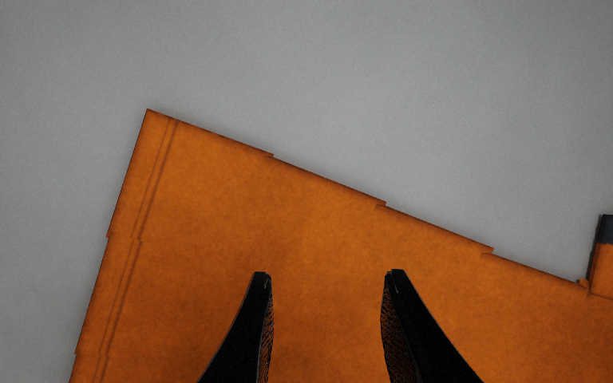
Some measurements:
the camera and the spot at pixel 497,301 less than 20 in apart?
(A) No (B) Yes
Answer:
B
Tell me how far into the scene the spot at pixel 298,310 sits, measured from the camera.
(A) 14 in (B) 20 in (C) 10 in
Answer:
C
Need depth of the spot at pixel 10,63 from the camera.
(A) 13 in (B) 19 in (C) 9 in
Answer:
C
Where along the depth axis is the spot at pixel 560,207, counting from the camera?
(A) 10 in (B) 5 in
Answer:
A
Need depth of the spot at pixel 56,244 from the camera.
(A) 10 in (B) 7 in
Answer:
A
